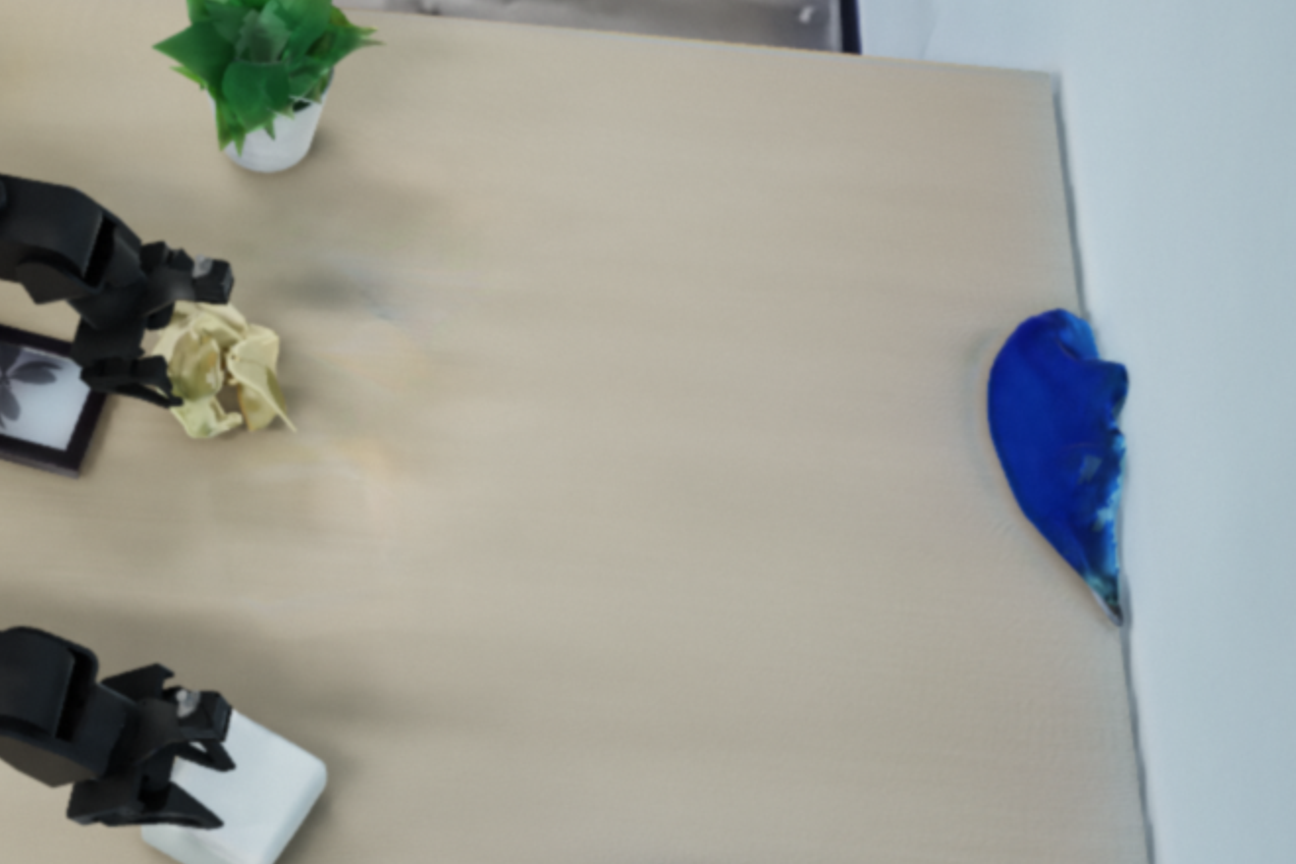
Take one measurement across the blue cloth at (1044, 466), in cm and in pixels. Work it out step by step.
Physical size ≈ 9.7 cm
Opposite edges: (1001, 465), (1124, 468)
Apparent size = √((1124 - 1001)² + (468 - 465)²) = 123 px
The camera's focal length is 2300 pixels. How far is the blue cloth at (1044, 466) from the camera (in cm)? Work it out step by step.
Depth = focal length · physical size / apparent size = 2300 · 9.7 / 123 = 181.4 cm
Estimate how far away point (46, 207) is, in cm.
169.8
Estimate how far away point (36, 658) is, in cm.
146.6
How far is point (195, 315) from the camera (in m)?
1.802
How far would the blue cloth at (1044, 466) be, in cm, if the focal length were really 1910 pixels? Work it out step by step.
Depth = focal length · physical size / apparent size = 1910 · 9.7 / 123 = 150.6 cm
